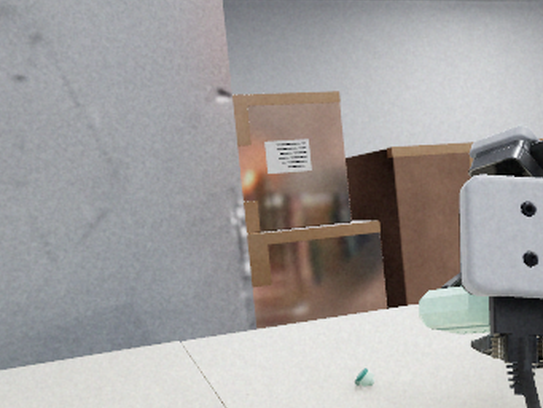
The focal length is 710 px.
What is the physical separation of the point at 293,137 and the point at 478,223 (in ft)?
4.404

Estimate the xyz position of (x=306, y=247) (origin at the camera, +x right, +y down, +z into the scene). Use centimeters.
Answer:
(7.7, 9.4, 152.4)

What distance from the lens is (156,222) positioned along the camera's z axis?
116.7 cm

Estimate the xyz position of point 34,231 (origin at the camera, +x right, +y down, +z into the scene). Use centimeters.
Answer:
(-33.4, 4.2, 108.4)

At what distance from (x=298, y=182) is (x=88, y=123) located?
579 mm

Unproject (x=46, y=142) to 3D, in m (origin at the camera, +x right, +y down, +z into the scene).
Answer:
(-0.319, -0.087, 1.099)

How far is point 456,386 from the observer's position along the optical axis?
0.572m

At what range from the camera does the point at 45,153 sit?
1.097 meters

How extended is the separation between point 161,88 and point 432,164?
0.799 m

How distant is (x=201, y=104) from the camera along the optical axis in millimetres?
1212

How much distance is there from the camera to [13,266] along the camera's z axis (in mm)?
1068

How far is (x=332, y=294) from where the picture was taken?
153.0 cm

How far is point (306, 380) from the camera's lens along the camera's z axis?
2.176ft

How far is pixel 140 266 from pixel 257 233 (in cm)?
40.5

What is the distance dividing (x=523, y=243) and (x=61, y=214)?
93.0 cm

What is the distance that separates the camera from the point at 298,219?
159.4 cm

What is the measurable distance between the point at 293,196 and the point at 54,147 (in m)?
0.612

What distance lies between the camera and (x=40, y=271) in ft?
3.557
